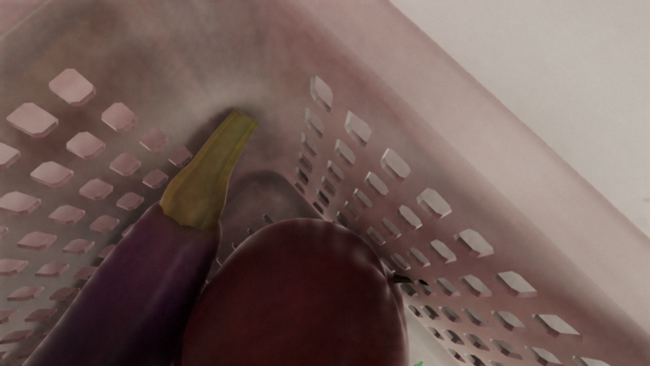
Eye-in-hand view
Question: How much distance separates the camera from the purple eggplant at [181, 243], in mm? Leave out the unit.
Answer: 102

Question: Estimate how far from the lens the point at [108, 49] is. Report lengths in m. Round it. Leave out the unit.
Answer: 0.08

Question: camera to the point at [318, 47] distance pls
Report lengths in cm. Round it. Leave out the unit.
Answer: 6

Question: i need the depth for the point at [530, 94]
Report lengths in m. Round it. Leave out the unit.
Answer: 0.17

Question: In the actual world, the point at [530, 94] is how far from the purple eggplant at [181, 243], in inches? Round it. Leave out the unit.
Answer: 6

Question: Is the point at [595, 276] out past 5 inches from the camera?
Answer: No.

